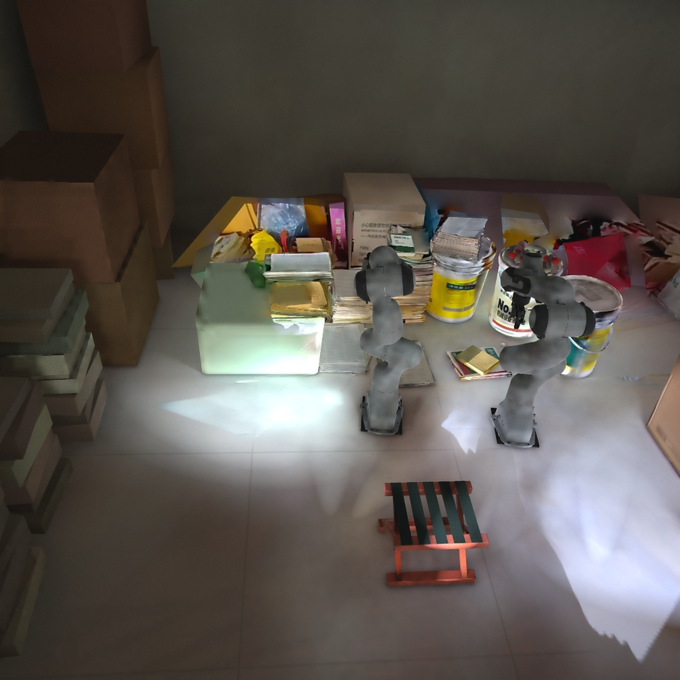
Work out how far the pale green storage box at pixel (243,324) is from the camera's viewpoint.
2.41 metres
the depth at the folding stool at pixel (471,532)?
1.80 metres
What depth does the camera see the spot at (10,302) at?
1.95 metres
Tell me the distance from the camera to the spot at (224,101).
3.16 metres
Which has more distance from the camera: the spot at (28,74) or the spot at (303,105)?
the spot at (303,105)
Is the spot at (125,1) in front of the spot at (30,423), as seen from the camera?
no
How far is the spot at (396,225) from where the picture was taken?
2.98 metres
